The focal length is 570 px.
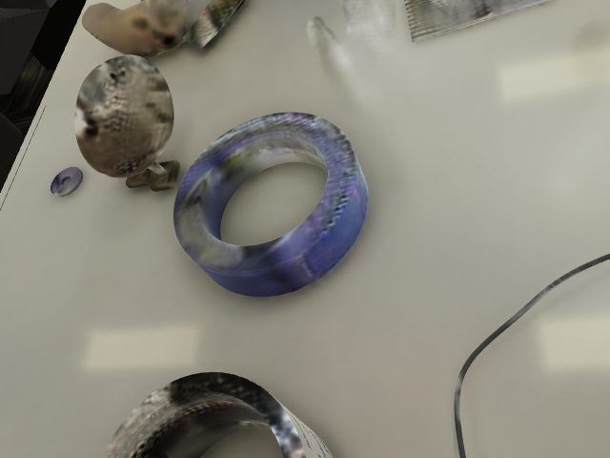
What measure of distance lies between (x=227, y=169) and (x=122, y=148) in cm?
6.1

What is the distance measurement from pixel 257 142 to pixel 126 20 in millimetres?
182

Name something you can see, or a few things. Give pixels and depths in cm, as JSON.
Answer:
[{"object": "blue tape roll", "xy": [272, 140], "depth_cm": 33.5}, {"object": "washer", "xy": [54, 186], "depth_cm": 41.1}, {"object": "dark grey cable", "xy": [474, 355], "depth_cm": 24.4}]

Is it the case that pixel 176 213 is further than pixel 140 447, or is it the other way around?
pixel 176 213

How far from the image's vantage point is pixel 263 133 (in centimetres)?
33.2

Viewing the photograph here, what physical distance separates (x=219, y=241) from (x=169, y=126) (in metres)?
0.10

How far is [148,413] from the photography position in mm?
226

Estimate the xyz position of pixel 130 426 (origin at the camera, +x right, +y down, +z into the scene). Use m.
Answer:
(-0.069, 0.078, 0.226)

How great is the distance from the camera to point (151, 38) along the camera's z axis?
441mm

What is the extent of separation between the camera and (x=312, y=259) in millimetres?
283

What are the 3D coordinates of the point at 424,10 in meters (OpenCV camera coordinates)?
(0.080, -0.146, 0.382)

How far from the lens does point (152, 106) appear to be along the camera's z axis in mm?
331

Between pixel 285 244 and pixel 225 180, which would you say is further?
pixel 225 180

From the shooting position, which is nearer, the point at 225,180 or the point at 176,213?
the point at 176,213

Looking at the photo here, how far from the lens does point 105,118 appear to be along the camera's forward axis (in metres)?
0.31

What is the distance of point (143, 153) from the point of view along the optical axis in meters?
0.34

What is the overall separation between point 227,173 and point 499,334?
0.18 m

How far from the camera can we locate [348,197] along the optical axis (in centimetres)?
28.6
